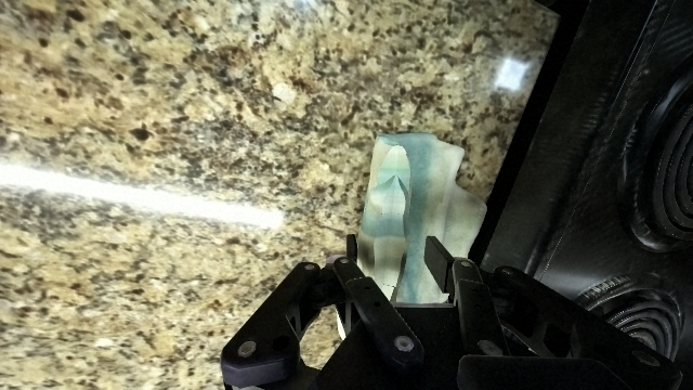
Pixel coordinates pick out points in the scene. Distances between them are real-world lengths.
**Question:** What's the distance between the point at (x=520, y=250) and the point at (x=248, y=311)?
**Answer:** 24.9 cm or so.

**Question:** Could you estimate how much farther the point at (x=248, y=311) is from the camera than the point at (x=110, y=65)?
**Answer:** Approximately 6.1 cm.

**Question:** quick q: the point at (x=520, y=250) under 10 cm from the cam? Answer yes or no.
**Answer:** No.

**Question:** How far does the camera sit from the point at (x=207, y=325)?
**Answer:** Roughly 20.1 cm from the viewpoint.

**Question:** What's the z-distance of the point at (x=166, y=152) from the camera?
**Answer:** The point at (x=166, y=152) sits about 16.1 cm away.

